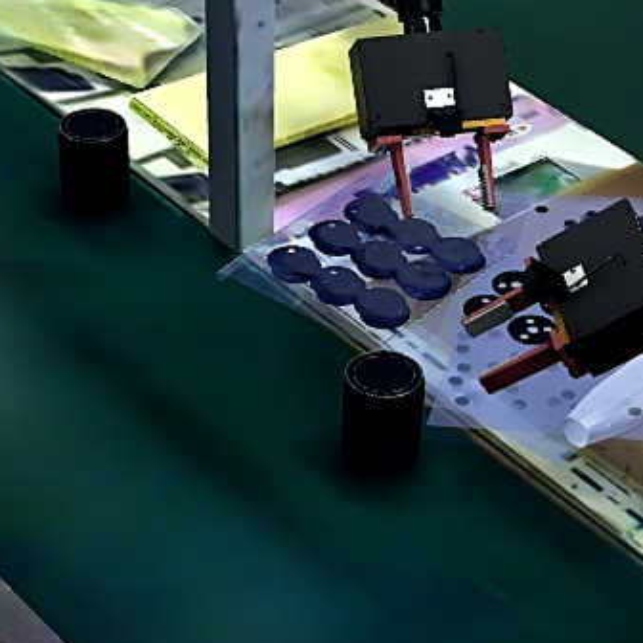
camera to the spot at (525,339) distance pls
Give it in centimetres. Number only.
209

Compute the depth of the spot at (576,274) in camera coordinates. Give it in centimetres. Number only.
188

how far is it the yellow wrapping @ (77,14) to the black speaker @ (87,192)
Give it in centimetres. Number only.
38

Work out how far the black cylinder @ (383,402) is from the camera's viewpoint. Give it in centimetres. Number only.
190

